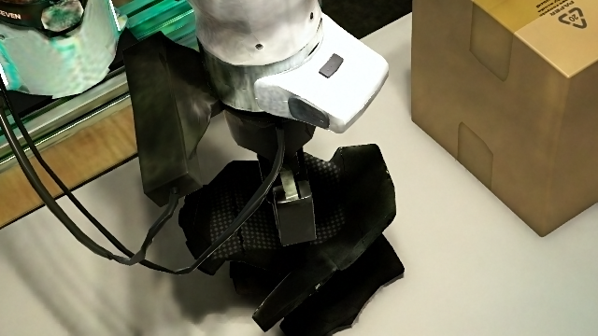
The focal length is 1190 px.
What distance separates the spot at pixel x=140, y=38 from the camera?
1446 millimeters.
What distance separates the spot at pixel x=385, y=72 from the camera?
819 millimeters.
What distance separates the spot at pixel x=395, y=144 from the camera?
1153 millimeters.
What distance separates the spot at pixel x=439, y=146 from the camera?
1148 millimeters.
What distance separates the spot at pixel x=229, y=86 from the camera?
814 millimeters.
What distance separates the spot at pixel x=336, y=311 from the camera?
1013 millimeters.
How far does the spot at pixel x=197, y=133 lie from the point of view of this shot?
824 millimeters.
